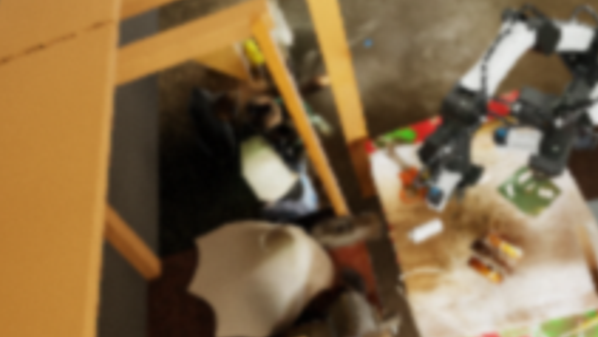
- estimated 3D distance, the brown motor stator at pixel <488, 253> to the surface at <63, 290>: 0.8 m
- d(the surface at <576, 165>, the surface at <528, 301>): 0.7 m
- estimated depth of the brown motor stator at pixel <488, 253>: 1.3 m
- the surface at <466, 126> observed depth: 1.3 m
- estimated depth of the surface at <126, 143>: 1.9 m
